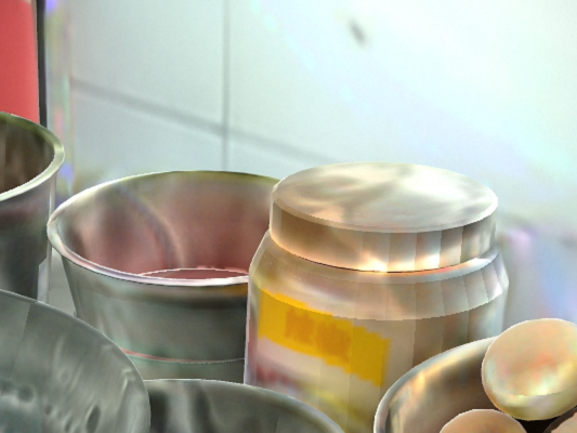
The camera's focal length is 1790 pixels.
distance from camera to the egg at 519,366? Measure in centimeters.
Maybe 73 cm.
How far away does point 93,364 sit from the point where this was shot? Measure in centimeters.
I'd say 63 cm.
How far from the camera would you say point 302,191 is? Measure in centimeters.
I'd say 80 cm.
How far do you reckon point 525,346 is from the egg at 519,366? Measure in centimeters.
Best guess: 1 cm.
